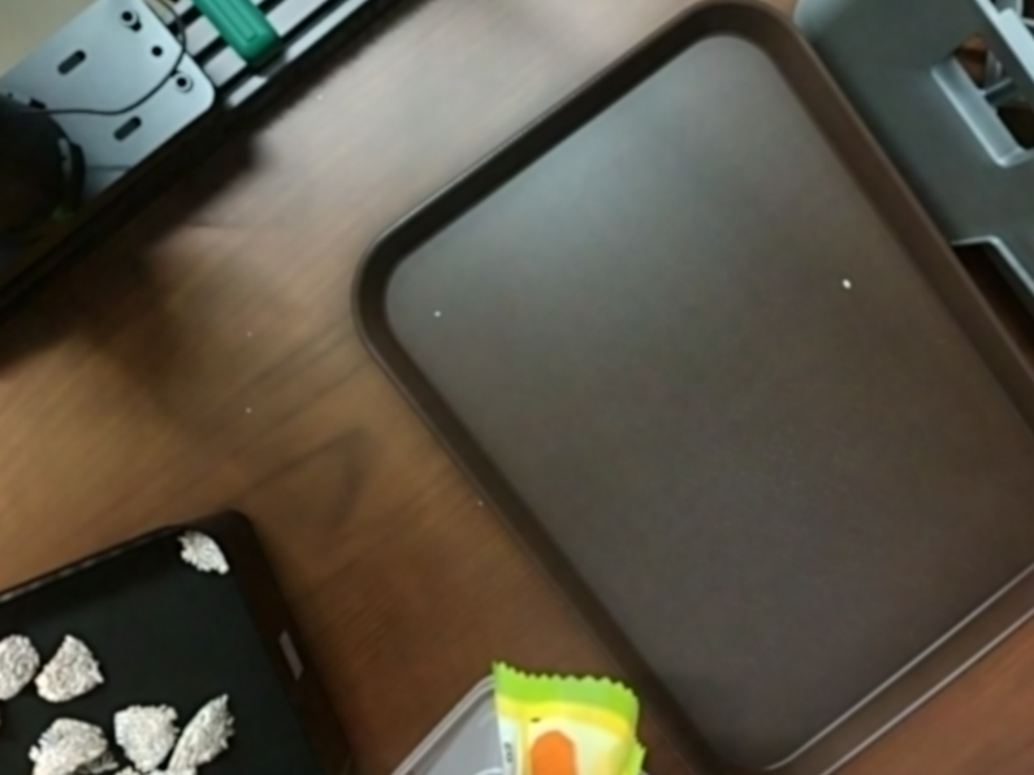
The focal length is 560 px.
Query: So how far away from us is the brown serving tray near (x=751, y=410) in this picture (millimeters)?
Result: 333mm
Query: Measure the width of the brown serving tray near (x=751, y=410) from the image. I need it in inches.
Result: 16.4in
